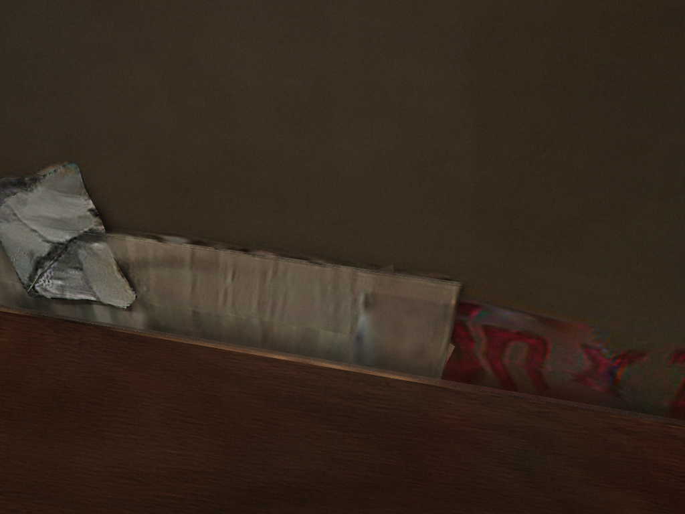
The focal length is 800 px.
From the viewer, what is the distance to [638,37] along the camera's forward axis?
0.692 ft

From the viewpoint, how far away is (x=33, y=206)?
28.6 cm

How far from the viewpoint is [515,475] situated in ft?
0.865

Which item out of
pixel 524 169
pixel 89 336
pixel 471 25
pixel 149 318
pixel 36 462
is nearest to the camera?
pixel 471 25

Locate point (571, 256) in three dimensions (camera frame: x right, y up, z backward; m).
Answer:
(0.075, 0.000, -0.261)

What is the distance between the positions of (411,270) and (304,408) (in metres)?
0.060

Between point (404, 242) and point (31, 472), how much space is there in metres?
0.144

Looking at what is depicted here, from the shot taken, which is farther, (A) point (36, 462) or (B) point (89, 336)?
(B) point (89, 336)

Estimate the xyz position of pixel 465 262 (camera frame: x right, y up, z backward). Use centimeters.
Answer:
(4.2, -0.2, -27.1)

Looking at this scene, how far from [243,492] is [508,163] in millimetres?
134

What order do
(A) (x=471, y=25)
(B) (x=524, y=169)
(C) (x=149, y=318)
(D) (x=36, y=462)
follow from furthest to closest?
(C) (x=149, y=318), (D) (x=36, y=462), (B) (x=524, y=169), (A) (x=471, y=25)

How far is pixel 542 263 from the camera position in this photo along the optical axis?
0.265m

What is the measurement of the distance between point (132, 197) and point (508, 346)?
0.145 m

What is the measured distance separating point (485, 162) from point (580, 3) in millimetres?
55

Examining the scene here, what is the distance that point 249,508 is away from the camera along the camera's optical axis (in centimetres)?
25.6

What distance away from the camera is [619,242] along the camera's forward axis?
254 mm

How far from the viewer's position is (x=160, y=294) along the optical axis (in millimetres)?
303

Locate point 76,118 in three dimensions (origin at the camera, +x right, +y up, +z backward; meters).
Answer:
(-0.087, 0.045, -0.262)

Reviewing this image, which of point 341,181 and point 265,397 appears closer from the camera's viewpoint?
point 341,181

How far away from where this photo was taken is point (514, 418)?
0.276m

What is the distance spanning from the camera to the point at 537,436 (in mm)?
272

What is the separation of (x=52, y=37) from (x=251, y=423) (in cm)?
13.9
